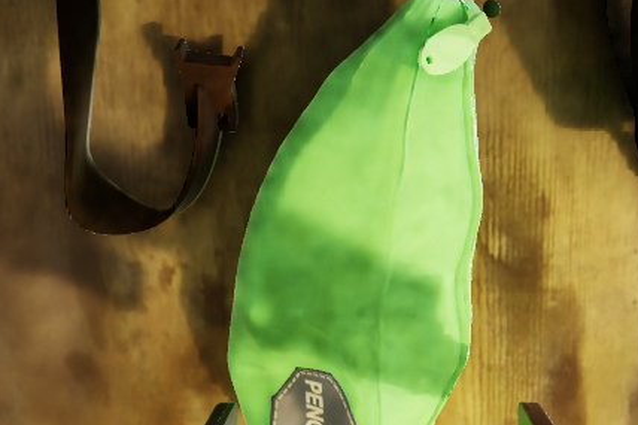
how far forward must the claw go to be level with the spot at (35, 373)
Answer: 4.8 cm.
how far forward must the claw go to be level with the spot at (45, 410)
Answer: 5.0 cm.
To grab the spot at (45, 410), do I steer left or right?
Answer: Left.
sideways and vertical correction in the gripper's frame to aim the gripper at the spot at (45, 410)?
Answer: Left: 14.4 cm; down: 2.6 cm.
